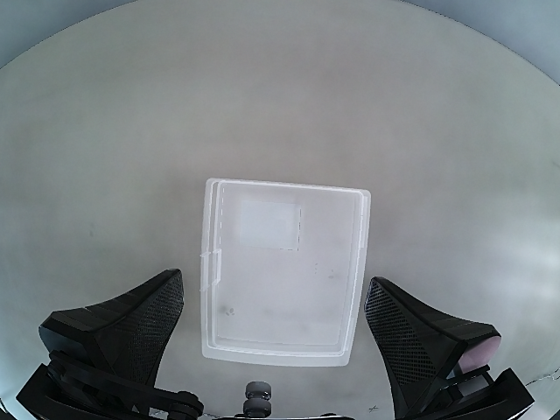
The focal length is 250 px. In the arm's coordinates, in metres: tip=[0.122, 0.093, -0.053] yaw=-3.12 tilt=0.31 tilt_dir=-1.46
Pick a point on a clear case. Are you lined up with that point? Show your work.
Clear case: pixel (255, 265)
Spot straight below the gripper: (276, 288)
Gap right in the picture ≈ -0.012 m
Gap up in the picture ≈ 0.012 m
Picture right, in the arm's axes = (cos(yaw), sin(yaw)) = (cos(-3.12), sin(-3.12)) = (-1.000, -0.022)
Picture up, in the arm's axes = (-sin(yaw), cos(yaw)) = (0.022, -1.000)
Move = gap right × picture right + gap up × picture up = -0.012 × (-1.000, -0.022) + 0.012 × (0.022, -1.000) = (0.012, -0.012) m
New position = tip + move = (0.122, 0.093) + (0.012, -0.012) = (0.134, 0.081) m
Length of the move = √(0.012² + (-0.012)²) = 0.017 m
Lined up (within 0.02 m)? 0.017 < 0.02, so yes
